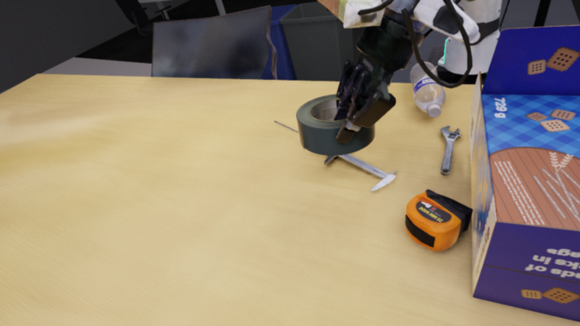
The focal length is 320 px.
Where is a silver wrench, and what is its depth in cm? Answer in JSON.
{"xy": [446, 136], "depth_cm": 66.1}
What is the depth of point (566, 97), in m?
0.425
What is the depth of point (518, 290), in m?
0.377
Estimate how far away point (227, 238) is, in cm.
58.9
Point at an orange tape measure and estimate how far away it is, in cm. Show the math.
Position in the image: (431, 223)
Edges: (423, 245), (447, 196)
Span in the image = √((447 - 423)² + (245 - 196)²) = 55 px
Real span ≈ 8.5 cm
Depth = focal length × real span / span in the image = 320 × 8.5 / 55 = 49.5 cm
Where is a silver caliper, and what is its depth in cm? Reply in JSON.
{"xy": [387, 180], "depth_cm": 61.0}
